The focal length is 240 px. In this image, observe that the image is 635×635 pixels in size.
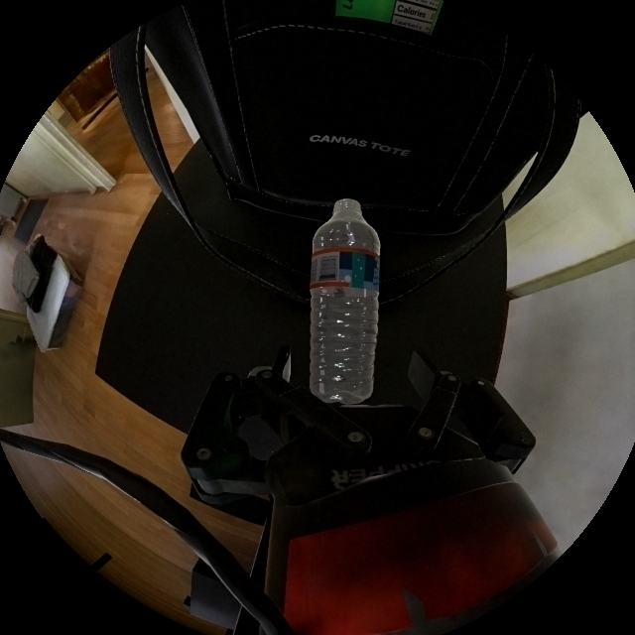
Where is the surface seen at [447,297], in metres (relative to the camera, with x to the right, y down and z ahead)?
(0.162, -0.025, 0.261)

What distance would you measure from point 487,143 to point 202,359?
1.240 ft

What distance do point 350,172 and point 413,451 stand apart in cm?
20.4

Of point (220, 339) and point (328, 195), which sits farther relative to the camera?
point (220, 339)

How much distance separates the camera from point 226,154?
213 millimetres

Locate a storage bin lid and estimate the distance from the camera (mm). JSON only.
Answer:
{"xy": [61, 270], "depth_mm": 586}

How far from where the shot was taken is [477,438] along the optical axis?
0.09 m

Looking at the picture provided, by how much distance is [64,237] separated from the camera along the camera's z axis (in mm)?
746

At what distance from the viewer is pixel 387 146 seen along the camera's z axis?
0.452ft

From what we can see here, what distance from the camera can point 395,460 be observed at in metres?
0.07

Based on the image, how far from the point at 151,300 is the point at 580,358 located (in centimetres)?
88.0

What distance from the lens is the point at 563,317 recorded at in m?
0.40

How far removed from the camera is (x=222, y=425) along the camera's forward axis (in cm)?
7.5

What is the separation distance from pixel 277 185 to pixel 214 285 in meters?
0.13

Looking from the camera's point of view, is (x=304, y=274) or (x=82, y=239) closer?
(x=304, y=274)

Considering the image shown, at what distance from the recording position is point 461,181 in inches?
7.49

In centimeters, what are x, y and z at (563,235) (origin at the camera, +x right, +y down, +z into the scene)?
(61.9, -20.6, 33.1)

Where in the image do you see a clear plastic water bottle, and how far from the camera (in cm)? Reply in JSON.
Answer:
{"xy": [352, 242], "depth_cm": 18.8}
